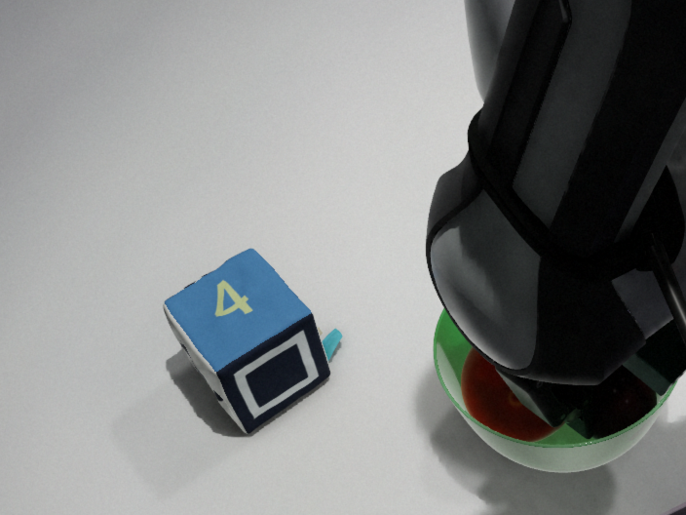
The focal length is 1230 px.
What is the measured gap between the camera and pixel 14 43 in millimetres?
1194

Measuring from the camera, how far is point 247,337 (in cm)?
81.5

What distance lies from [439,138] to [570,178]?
0.62 m

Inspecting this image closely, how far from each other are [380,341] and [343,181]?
0.16 m

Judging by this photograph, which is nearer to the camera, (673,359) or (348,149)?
(673,359)

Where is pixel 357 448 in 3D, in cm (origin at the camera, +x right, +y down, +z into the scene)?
(1.0, 13.0, 84.3)

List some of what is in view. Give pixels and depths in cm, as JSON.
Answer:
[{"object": "toy block", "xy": [253, 369], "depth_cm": 82.0}]

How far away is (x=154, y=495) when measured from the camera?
2.781ft

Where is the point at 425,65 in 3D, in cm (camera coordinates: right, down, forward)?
(7.1, -16.6, 106.9)

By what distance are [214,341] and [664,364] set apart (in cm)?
34.1

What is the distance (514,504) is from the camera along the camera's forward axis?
796 millimetres

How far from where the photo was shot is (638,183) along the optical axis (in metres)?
0.39

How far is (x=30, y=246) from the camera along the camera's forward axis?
40.08 inches

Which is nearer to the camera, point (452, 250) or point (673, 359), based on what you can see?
point (452, 250)

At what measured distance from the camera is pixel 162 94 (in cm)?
110.8

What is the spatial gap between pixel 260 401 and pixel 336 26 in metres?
0.42

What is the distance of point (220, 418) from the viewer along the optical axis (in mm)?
877

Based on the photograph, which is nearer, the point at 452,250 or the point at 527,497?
the point at 452,250
